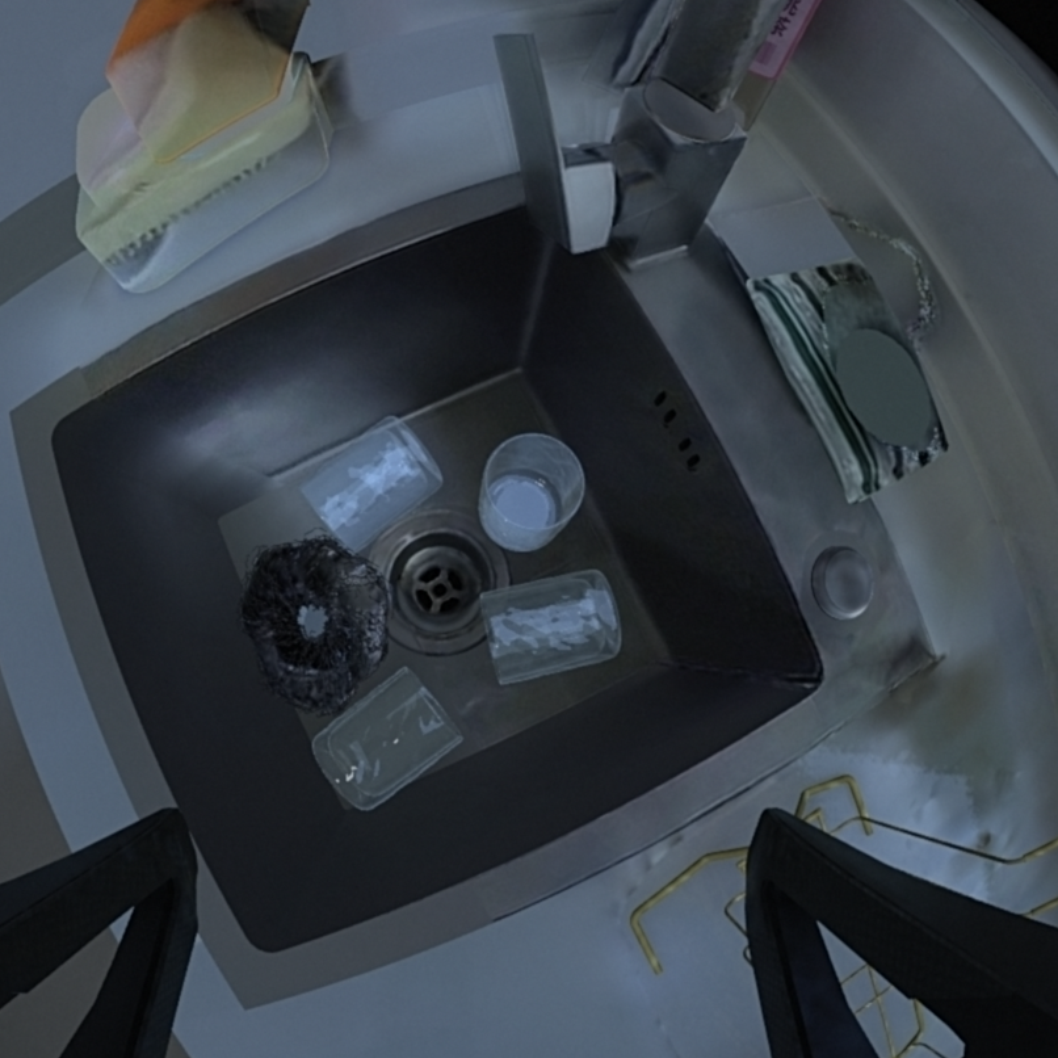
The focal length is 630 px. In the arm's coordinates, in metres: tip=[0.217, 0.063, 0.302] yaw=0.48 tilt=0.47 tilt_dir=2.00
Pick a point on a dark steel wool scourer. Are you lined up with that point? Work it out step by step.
Dark steel wool scourer: pixel (348, 628)
Going straight down, the gripper lands at: (456, 695)
Gap right in the picture ≈ -0.064 m
Gap up in the picture ≈ 0.048 m
Picture right, in the arm's axes = (cos(yaw), sin(yaw)) = (cos(0.48), sin(0.48)) = (0.887, 0.462)
Picture up, in the arm's axes = (-sin(yaw), cos(yaw)) = (-0.462, 0.887)
Move = gap right * picture right + gap up * picture up = -0.064 * (0.887, 0.462) + 0.048 * (-0.462, 0.887) = (-0.079, 0.013) m
Target = tip + move = (0.217, 0.063) + (-0.079, 0.013) = (0.138, 0.076) m
Length of the move = sqrt((-0.079)^2 + 0.013^2) = 0.080 m
Lined up (within 0.02 m)? 0.080 >= 0.02, so no
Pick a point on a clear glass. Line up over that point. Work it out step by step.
Clear glass: pixel (397, 755)
Going straight down, the gripper lands at: (456, 695)
Gap right in the picture ≈ -0.040 m
Gap up in the picture ≈ -0.036 m
Picture right, in the arm's axes = (cos(yaw), sin(yaw)) = (cos(0.48), sin(0.48)) = (0.887, 0.462)
Picture up, in the arm's axes = (-sin(yaw), cos(yaw)) = (-0.462, 0.887)
Move = gap right * picture right + gap up * picture up = -0.040 * (0.887, 0.462) + (-0.036) * (-0.462, 0.887) = (-0.019, -0.050) m
Target = tip + move = (0.217, 0.063) + (-0.019, -0.050) = (0.198, 0.013) m
Length of the move = sqrt((-0.019)^2 + (-0.050)^2) = 0.053 m
Lined up before moving (within 0.02 m)? 0.053 >= 0.02, so no
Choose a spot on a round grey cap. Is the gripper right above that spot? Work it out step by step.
Round grey cap: pixel (840, 593)
Going straight down, the gripper lands at: (456, 695)
Gap right in the picture ≈ 0.189 m
Gap up in the picture ≈ 0.058 m
Picture right, in the arm's axes = (cos(yaw), sin(yaw)) = (cos(0.48), sin(0.48)) = (0.887, 0.462)
Picture up, in the arm's axes = (-sin(yaw), cos(yaw)) = (-0.462, 0.887)
Move = gap right * picture right + gap up * picture up = 0.189 * (0.887, 0.462) + 0.058 * (-0.462, 0.887) = (0.141, 0.139) m
Target = tip + move = (0.217, 0.063) + (0.141, 0.139) = (0.358, 0.202) m
Length of the move = sqrt(0.141^2 + 0.139^2) = 0.198 m
Lined up (within 0.02 m)? 0.198 >= 0.02, so no
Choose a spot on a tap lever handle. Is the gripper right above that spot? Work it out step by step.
Tap lever handle: pixel (580, 183)
Going straight down, the gripper lands at: (456, 695)
Gap right in the picture ≈ 0.051 m
Gap up in the picture ≈ 0.228 m
Picture right, in the arm's axes = (cos(yaw), sin(yaw)) = (cos(0.48), sin(0.48)) = (0.887, 0.462)
Picture up, in the arm's axes = (-sin(yaw), cos(yaw)) = (-0.462, 0.887)
Move = gap right * picture right + gap up * picture up = 0.051 * (0.887, 0.462) + 0.228 * (-0.462, 0.887) = (-0.060, 0.226) m
Target = tip + move = (0.217, 0.063) + (-0.060, 0.226) = (0.157, 0.289) m
Length of the move = sqrt((-0.060)^2 + 0.226^2) = 0.234 m
Lined up (within 0.02 m)? 0.234 >= 0.02, so no
